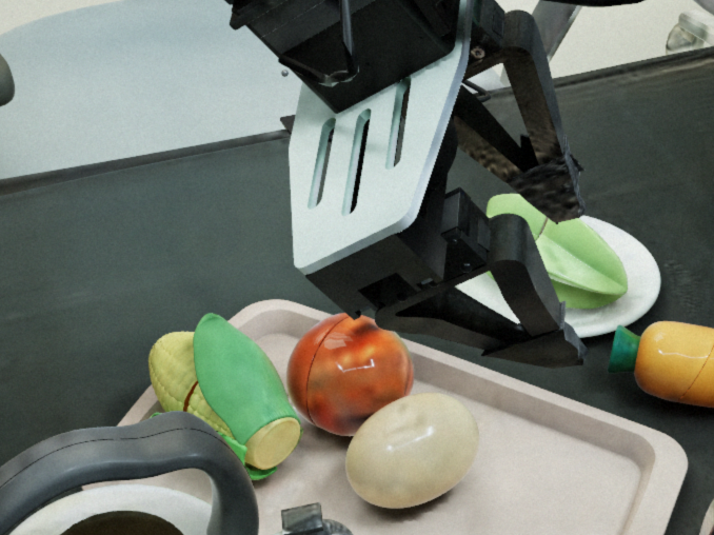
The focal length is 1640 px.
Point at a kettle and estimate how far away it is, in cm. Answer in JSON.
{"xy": [239, 510], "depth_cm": 53.9}
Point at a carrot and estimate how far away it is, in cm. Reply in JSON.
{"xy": [683, 352], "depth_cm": 70.4}
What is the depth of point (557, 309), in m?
0.518
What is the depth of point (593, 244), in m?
0.758
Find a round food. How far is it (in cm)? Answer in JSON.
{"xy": [396, 462], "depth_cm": 63.8}
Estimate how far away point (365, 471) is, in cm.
64.1
